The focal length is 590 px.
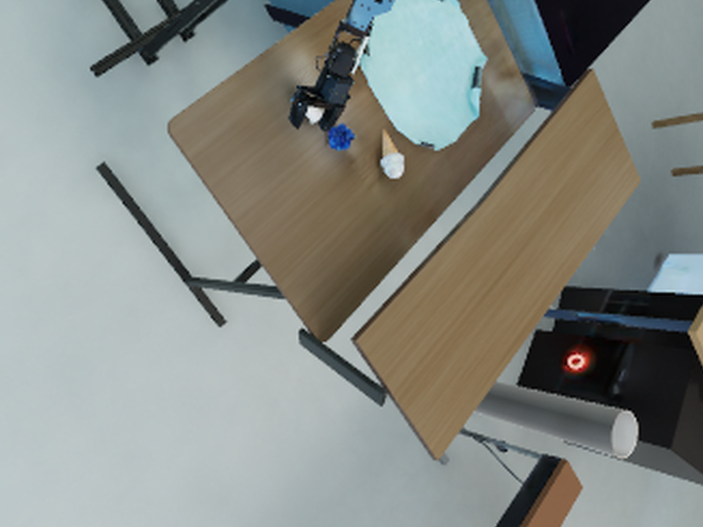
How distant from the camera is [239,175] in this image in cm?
95.3

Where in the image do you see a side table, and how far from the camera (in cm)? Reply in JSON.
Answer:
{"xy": [549, 489], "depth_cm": 169.6}

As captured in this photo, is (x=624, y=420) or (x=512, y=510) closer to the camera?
(x=512, y=510)

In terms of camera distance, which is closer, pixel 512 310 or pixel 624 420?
pixel 512 310

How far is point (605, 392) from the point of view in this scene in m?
2.29

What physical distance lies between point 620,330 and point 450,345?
167.6 centimetres

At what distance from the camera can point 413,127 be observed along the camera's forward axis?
118.2 cm

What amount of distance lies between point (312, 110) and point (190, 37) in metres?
0.83

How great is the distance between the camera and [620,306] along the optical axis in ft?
8.28

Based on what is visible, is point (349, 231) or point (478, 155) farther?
point (478, 155)

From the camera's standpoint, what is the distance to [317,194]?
1048 mm

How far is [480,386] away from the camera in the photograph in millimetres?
1123

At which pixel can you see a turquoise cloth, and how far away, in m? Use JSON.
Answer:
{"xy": [422, 57], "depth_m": 1.192}

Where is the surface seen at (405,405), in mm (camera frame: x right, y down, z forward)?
(88, 237, 1011)

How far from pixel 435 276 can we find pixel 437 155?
30.4 centimetres

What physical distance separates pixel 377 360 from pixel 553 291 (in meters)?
0.47

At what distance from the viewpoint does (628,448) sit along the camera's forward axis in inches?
77.23

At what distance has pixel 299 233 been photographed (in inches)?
40.45

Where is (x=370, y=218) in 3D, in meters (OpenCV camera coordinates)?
(0.036, -0.086, 1.124)
